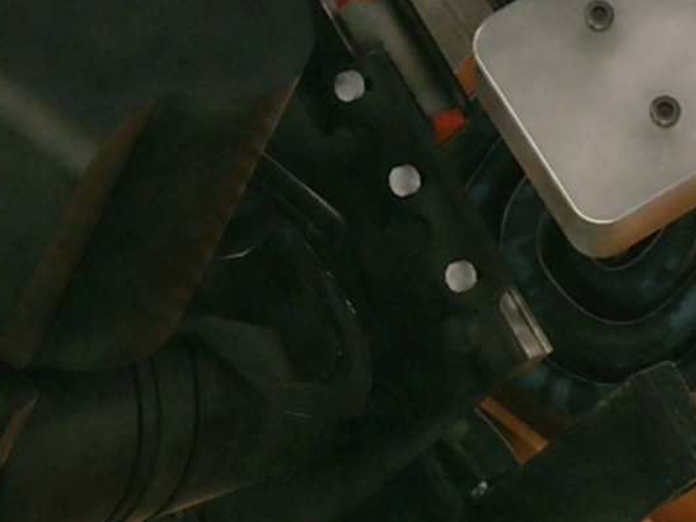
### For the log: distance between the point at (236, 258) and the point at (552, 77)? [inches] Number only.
2.6

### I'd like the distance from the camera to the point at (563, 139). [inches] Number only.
25.6

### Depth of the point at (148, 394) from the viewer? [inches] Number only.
25.8

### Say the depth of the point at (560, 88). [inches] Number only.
25.7

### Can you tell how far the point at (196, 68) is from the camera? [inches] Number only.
23.2

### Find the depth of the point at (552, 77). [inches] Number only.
25.7

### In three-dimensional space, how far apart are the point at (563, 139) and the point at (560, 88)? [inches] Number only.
0.4

